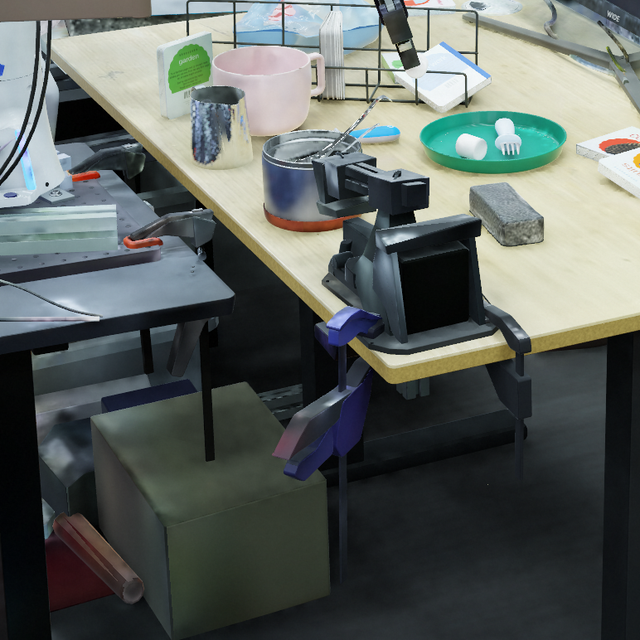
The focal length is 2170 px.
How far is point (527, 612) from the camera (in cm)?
313.2
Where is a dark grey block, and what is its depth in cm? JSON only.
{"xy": [513, 225], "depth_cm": 243.5}
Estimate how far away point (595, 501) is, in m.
3.429
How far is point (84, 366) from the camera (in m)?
3.474
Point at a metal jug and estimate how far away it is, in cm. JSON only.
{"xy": [210, 117], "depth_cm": 264.2}
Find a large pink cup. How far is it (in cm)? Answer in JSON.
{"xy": [285, 79], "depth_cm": 273.3}
